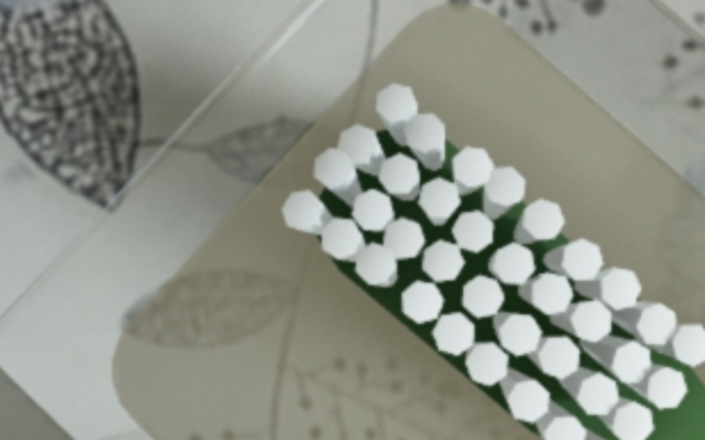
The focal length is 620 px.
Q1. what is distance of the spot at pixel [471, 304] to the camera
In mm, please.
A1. 91

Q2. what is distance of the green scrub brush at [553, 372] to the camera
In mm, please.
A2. 89

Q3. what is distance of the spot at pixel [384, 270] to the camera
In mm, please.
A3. 93

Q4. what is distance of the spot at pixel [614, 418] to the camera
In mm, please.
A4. 87

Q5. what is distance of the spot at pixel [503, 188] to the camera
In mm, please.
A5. 92

